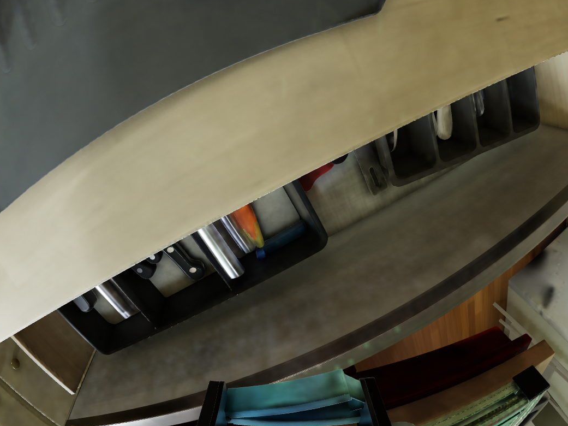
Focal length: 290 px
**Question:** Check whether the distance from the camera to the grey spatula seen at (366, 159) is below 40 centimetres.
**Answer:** Yes

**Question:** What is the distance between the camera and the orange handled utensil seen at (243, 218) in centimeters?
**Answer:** 28.8 centimetres

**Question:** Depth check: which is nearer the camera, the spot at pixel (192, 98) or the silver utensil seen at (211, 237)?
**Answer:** The spot at pixel (192, 98)

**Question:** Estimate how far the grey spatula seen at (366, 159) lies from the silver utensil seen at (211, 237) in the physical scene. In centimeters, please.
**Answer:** 17.9 centimetres

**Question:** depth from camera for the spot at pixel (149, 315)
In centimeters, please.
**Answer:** 29.1 centimetres

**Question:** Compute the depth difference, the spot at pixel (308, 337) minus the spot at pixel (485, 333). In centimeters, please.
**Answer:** -10.0 centimetres

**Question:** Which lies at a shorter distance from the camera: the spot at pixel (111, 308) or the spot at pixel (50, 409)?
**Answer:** The spot at pixel (111, 308)

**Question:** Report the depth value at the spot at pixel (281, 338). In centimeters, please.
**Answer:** 23.6 centimetres

